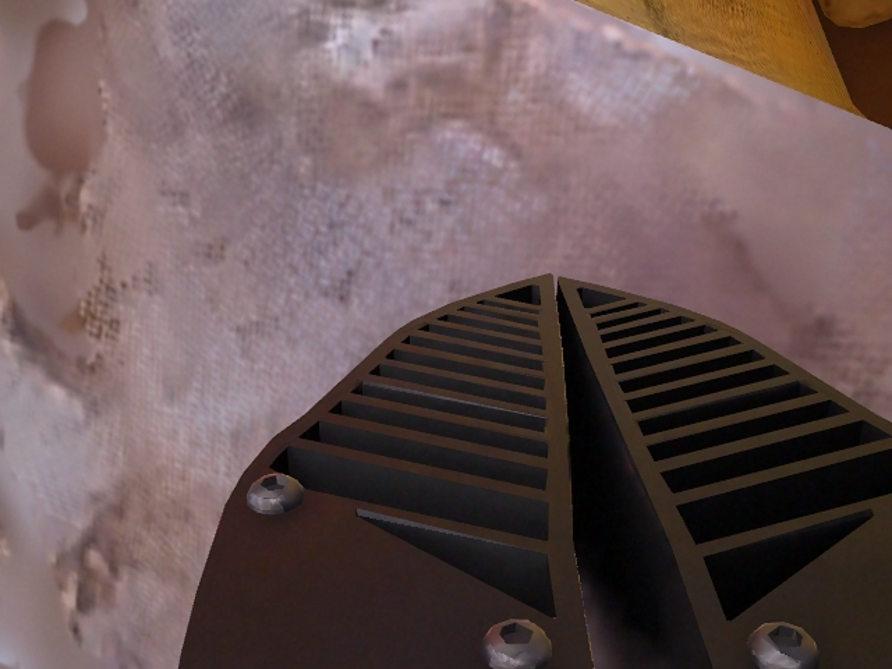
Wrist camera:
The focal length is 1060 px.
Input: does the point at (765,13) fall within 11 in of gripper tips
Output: Nope
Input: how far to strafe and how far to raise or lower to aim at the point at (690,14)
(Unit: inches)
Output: right by 2.5, then up by 0.2
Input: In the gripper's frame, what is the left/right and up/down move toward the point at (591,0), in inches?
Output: right by 0.8, then up by 0.9
